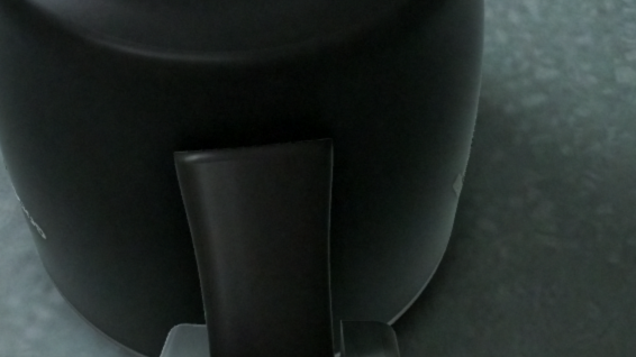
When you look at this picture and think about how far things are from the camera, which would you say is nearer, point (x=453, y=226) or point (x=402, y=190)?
point (x=402, y=190)
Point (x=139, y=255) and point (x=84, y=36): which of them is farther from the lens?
point (x=139, y=255)
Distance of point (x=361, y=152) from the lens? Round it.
~13 cm
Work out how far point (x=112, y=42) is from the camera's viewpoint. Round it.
~11 cm
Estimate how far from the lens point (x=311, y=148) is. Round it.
~12 cm
